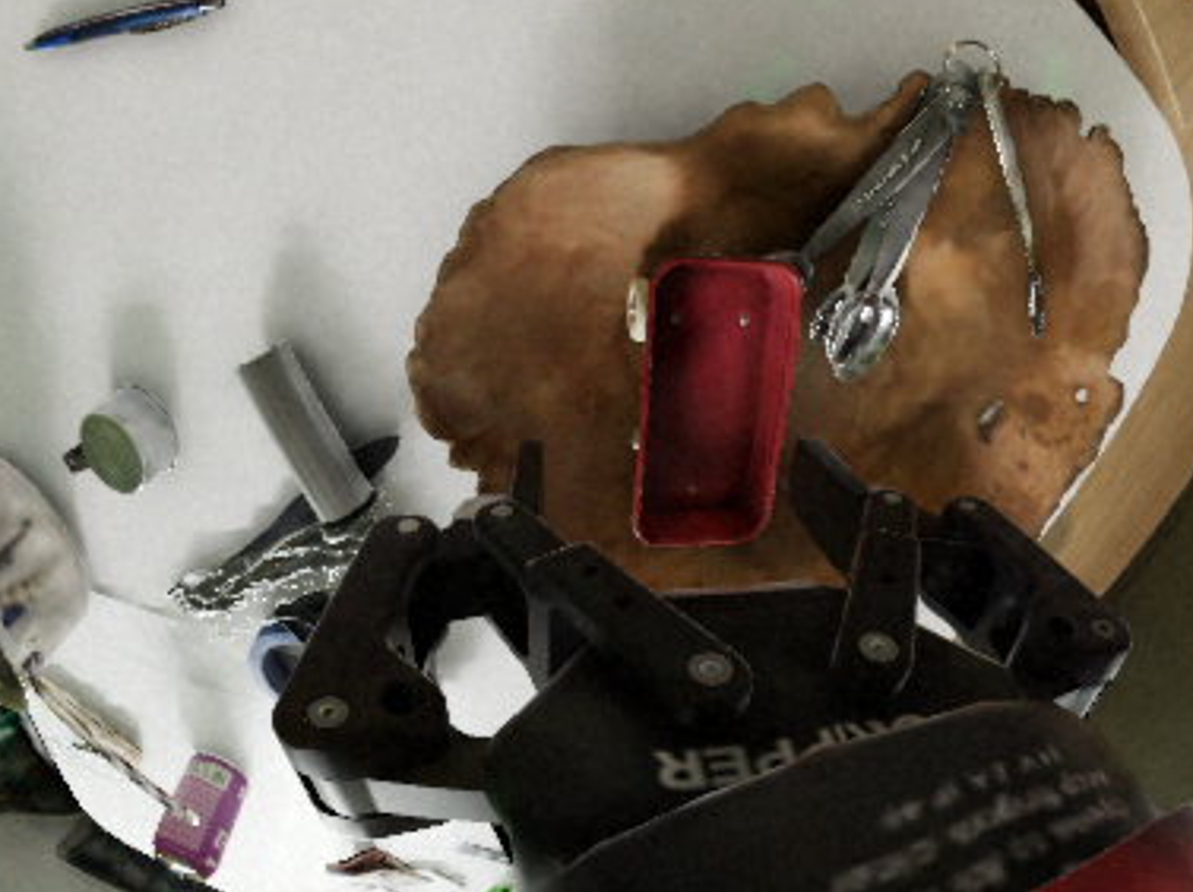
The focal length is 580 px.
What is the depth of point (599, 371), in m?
0.218
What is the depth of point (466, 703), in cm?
33.7
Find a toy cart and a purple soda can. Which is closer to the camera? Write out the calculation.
Toy cart: at (716, 441), depth ~ 20.5 cm
Purple soda can: at (226, 789), depth ~ 37.7 cm
Depths: 20.5 < 37.7
Closer: toy cart
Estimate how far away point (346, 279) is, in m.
0.228
